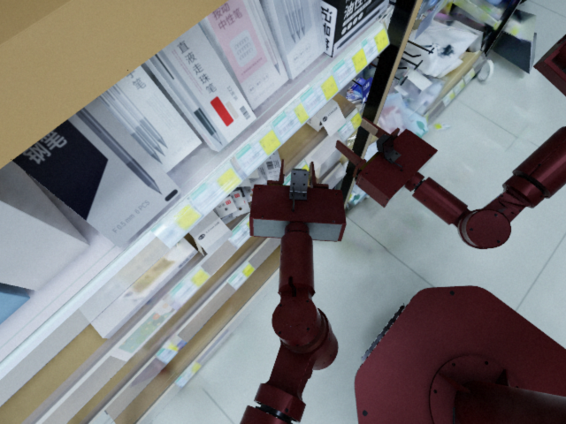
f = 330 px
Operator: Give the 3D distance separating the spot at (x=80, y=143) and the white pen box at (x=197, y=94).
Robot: 140mm
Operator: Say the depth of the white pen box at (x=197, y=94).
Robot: 403mm
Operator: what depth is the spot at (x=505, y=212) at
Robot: 499mm
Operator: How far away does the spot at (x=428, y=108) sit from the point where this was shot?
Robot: 1340mm
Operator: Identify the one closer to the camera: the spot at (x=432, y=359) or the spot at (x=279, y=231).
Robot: the spot at (x=279, y=231)
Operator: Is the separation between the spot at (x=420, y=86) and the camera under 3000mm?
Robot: yes
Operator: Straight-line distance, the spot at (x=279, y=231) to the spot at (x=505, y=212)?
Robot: 337mm
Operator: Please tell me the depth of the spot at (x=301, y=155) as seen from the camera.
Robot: 689mm
